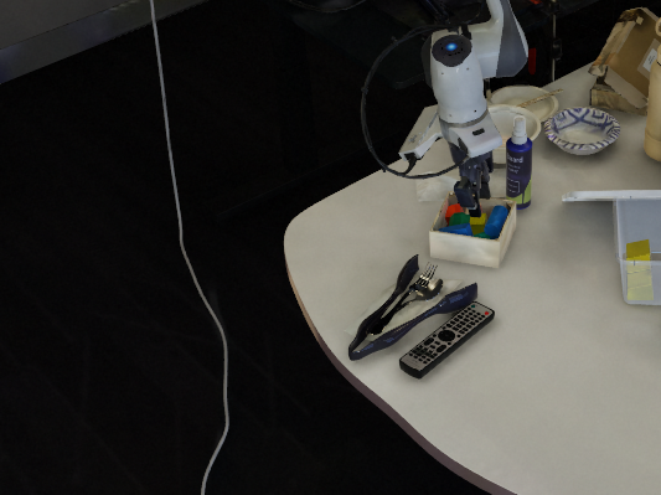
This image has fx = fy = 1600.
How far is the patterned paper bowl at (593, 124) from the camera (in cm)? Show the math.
Real span ~ 14.8 cm
Edge pixels: (544, 130), (619, 130)
Span in pixels = 619 - 544 = 75 px
Depth = focal length * real span / span in pixels = 1600 * 14.8 / 75 = 315.7 cm
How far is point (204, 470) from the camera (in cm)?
355.1
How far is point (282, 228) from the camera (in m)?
4.25
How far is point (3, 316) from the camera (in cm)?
400.1
